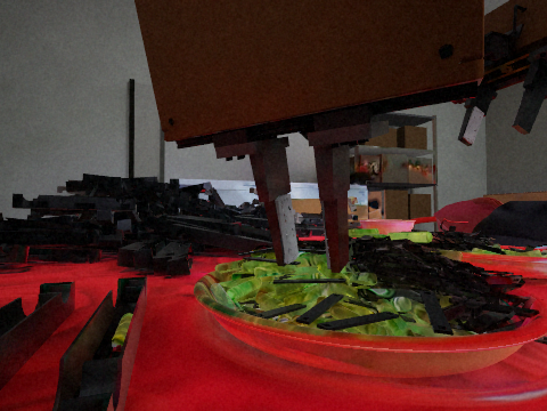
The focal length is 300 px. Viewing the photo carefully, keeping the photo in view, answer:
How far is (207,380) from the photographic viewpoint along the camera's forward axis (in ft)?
0.484

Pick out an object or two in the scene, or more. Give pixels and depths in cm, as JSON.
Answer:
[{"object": "strip", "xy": [320, 308], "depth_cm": 17.6}, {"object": "black housing", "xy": [89, 353], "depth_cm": 15.5}, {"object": "red bowl", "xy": [307, 351], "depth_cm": 14.8}]

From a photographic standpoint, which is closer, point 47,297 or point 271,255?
point 47,297

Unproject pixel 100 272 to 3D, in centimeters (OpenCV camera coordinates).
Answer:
(-24.2, 9.3, 40.9)

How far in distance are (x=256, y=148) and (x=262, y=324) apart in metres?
0.087

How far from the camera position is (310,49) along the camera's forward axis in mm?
123

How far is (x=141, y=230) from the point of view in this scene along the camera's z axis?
666mm

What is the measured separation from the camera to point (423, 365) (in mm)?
141

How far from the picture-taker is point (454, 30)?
10.0 cm

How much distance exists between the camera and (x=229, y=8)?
136mm

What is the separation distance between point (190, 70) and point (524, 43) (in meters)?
0.328

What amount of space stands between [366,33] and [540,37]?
0.289 meters

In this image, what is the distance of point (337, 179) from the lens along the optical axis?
5.81 inches

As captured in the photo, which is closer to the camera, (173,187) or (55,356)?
(55,356)

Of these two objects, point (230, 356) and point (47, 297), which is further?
point (47, 297)

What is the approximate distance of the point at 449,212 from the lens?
1.527m

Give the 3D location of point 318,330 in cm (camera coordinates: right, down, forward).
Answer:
(2.0, 5.7, 13.9)

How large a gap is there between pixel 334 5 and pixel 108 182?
2.003 feet
